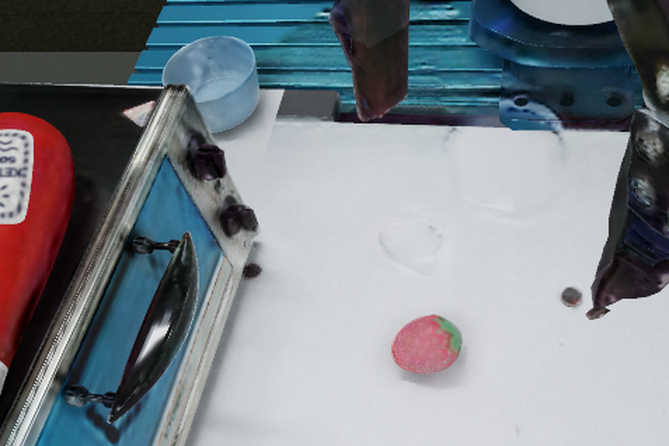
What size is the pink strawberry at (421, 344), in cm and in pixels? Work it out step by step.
True span ≈ 5.9 cm
Opposite edges: (391, 344), (461, 344)
Apparent span = 461 - 391 = 70 px
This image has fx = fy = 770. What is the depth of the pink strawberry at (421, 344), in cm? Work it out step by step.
Distance from the camera = focal length · true span / apparent span = 770 · 5.9 / 70 = 64.9 cm
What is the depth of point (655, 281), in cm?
17.1
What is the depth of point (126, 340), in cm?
55.8
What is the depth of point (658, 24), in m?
0.12
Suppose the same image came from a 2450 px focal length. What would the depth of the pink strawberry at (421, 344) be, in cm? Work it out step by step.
Distance from the camera = focal length · true span / apparent span = 2450 · 5.9 / 70 = 206.5 cm
